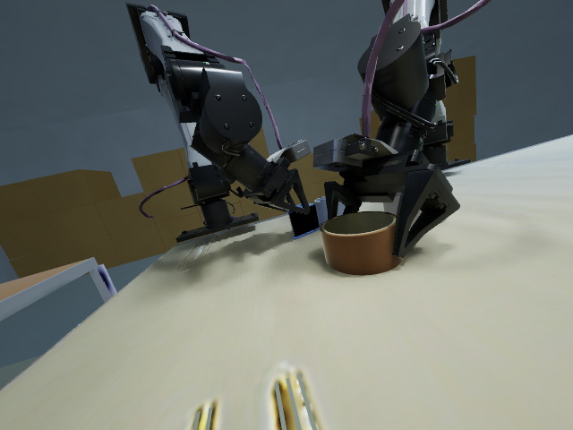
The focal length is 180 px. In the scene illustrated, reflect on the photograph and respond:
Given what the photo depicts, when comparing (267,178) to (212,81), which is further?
(267,178)

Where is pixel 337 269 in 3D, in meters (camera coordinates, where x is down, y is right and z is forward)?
(0.059, 0.056, 0.200)

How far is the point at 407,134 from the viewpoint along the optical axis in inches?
8.34

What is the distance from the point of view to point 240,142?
19.0 centimetres

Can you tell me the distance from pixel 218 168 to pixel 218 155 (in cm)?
17.7

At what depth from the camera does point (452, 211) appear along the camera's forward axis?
18.4 cm

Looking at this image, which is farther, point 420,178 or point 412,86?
point 412,86

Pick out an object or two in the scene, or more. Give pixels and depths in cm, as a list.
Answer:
- brown tape roll (350, 243): 17.9 cm

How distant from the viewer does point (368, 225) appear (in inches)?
9.63

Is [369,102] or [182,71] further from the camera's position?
[182,71]

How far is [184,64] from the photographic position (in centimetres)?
22.0

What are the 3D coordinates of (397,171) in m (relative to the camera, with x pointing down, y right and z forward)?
(-0.043, 0.110, 0.182)

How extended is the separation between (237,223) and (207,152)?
22.2 cm

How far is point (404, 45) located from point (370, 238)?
18.0 cm

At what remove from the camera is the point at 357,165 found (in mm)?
191

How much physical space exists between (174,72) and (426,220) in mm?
325

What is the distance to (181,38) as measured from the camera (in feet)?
0.839

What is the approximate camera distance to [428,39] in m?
0.238
